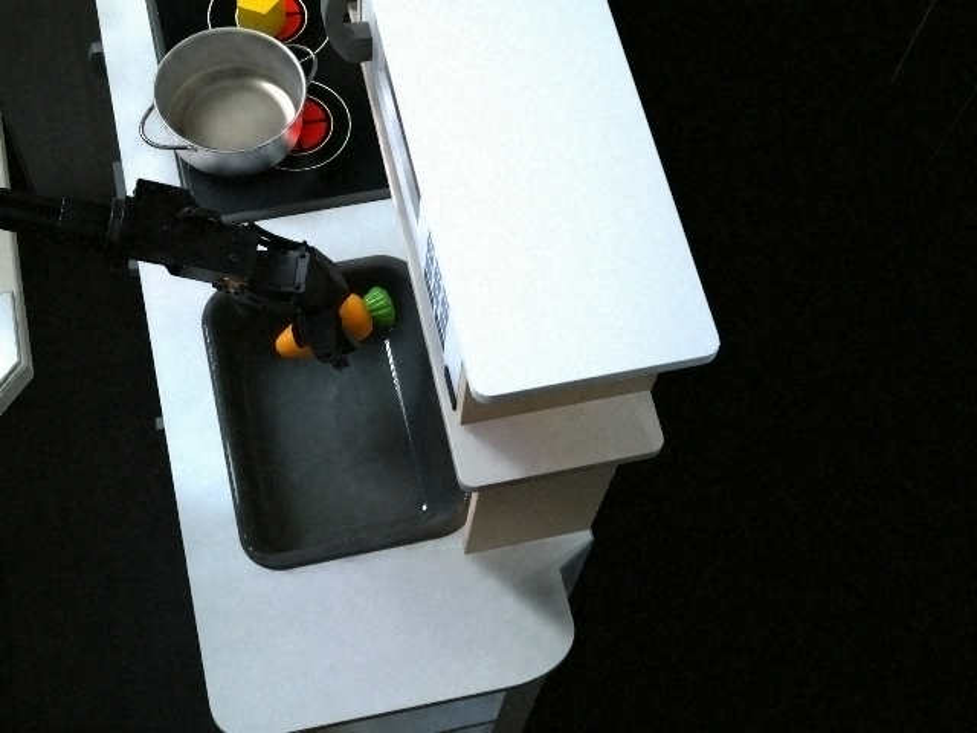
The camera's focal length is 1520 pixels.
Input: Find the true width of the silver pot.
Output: 0.12 meters
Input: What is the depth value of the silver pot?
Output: 1.27 meters
